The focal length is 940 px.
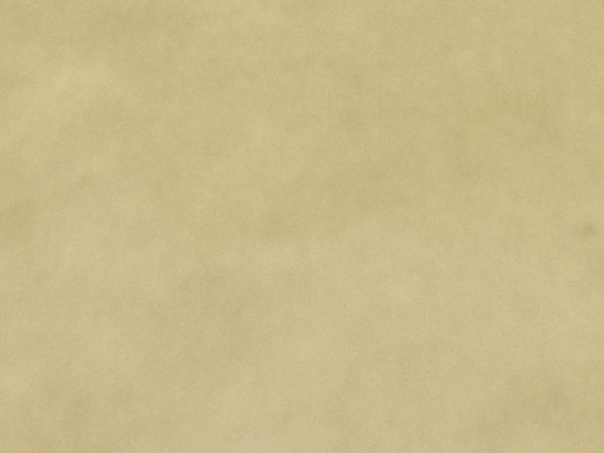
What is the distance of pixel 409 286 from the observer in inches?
1.33

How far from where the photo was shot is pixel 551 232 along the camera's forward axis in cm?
3.5

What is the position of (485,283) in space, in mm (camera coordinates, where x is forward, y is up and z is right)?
(34, -2, 6)

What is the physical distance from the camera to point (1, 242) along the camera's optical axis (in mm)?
36

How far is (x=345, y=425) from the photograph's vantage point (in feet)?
0.101

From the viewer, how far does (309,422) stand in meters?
0.031

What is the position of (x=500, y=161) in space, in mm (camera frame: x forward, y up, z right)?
(37, 3, 8)

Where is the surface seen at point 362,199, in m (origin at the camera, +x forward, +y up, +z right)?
(0.036, 0.001, 0.002)

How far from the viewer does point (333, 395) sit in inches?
1.24

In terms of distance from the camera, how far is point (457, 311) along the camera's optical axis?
0.033 m

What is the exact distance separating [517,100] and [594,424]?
1.4 cm

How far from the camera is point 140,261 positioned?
35 mm

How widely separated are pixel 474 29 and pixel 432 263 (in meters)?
0.012

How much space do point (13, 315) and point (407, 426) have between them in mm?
15

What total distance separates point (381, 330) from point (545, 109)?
0.012 metres

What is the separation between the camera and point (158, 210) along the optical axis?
0.120 feet
